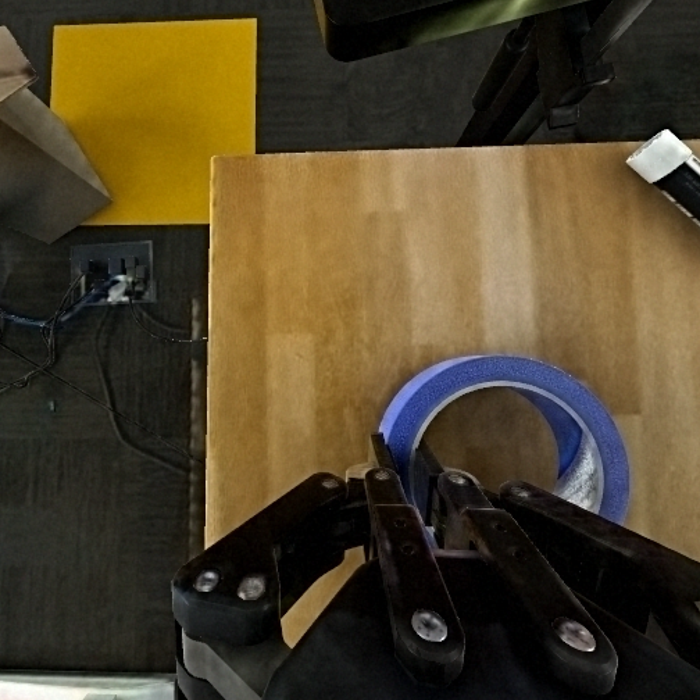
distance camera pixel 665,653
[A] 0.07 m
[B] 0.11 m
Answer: [A] 0.07 m
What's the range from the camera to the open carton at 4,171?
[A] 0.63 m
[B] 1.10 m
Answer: [A] 0.63 m
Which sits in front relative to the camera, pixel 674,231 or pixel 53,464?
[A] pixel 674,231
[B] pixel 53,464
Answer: [A] pixel 674,231
